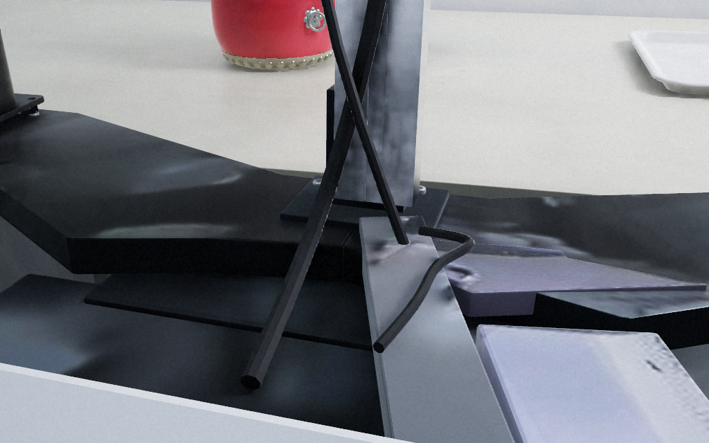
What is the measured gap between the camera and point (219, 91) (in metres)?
0.711

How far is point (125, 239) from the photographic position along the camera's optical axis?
1.155 ft

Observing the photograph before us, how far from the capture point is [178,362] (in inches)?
11.77

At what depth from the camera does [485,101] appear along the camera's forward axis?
2.208 feet

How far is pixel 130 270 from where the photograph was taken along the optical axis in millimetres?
359

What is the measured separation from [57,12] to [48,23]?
0.321 feet

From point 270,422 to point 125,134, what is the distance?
1.115 ft

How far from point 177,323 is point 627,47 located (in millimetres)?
726

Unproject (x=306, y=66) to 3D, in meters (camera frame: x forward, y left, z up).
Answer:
(0.801, 0.051, 0.163)

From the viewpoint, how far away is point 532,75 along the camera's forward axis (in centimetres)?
75.9

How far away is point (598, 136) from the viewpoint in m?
0.580

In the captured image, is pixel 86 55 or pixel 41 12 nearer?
pixel 86 55

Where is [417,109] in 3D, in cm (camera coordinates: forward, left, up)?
(34.4, -2.9, 5.1)

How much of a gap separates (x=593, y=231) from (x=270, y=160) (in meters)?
0.246

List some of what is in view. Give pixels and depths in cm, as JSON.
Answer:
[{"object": "white tray", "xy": [689, 52], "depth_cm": 83.8}]

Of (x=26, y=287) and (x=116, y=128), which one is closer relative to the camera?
(x=26, y=287)

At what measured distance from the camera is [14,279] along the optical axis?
158.0 cm

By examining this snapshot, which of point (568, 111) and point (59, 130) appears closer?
point (59, 130)
